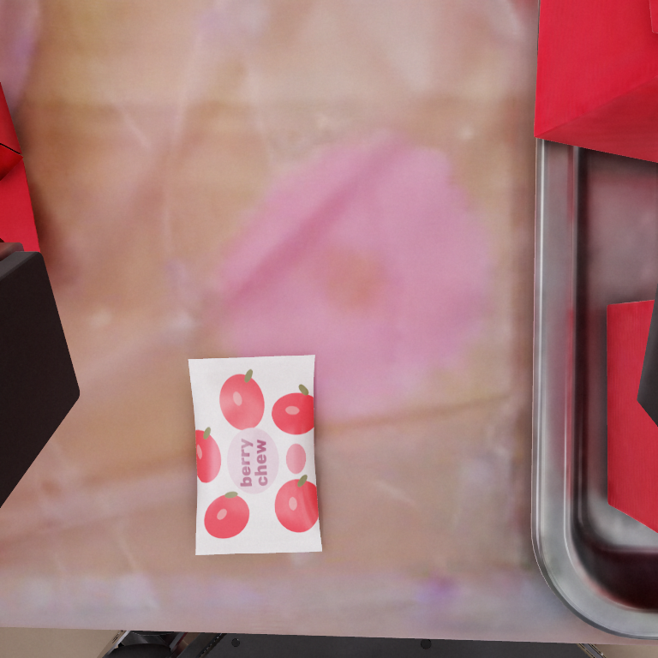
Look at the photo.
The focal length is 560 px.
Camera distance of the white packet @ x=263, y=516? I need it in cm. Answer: 18.8cm
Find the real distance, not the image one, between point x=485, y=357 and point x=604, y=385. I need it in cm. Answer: 4.1cm
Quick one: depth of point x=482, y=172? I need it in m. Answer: 0.192m
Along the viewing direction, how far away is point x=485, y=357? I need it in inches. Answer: 7.6in
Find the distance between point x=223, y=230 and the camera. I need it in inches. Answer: 7.6in
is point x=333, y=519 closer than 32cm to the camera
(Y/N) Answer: Y
